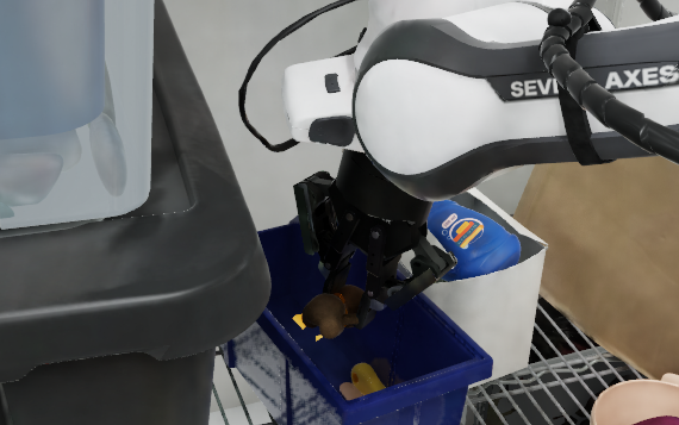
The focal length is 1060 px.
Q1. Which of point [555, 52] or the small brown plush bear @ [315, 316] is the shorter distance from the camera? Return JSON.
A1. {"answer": "point [555, 52]"}

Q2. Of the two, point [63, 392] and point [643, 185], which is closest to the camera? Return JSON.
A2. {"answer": "point [63, 392]"}

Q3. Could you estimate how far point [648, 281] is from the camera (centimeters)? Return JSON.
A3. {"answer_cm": 100.2}

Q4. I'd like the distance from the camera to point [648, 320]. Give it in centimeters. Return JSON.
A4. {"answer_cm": 100.5}

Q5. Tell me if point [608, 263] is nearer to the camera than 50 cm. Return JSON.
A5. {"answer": false}

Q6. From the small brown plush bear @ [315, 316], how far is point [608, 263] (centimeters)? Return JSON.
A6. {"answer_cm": 36.6}

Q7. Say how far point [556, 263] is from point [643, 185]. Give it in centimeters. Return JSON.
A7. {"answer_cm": 14.2}

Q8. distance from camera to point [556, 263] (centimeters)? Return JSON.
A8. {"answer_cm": 111.4}

